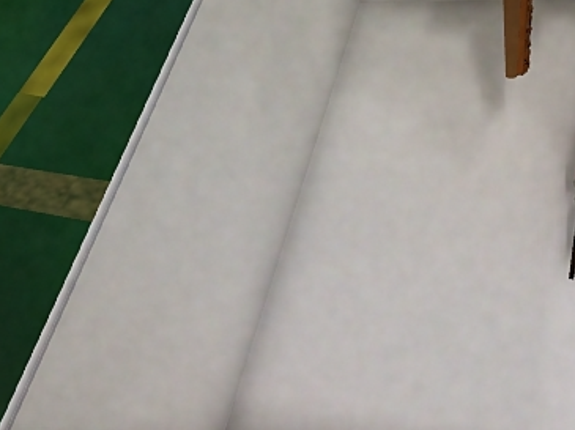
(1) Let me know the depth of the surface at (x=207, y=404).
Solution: 31.9 cm
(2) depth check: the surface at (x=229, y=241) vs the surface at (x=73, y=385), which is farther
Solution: the surface at (x=229, y=241)
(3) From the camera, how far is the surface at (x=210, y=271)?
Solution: 31.7 cm
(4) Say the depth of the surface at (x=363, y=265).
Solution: 35.6 cm
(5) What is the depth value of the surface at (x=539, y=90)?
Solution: 37.9 cm
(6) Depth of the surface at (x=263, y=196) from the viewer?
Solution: 35.7 cm
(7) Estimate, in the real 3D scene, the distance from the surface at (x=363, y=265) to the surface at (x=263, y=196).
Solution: 5.4 cm
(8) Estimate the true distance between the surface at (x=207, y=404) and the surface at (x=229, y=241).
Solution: 6.6 cm
